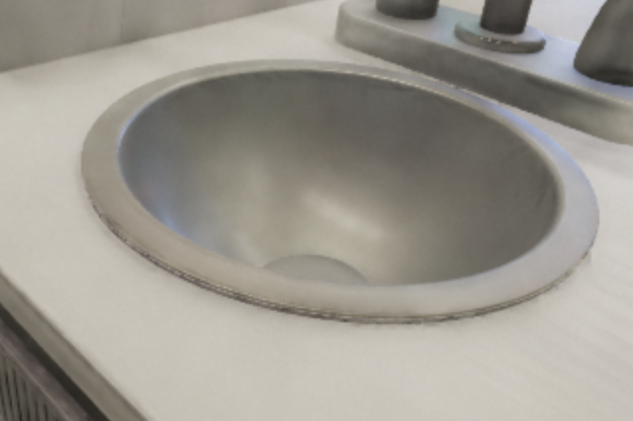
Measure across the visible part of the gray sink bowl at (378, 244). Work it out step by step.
True size ≈ 15.4 cm
Edge pixels: (81, 159), (598, 224)
Size in the image = √((598 - 81)² + (224 - 159)²) = 521 px
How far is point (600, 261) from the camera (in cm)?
18.2
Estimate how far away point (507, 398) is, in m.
0.138
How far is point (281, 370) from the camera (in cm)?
14.0
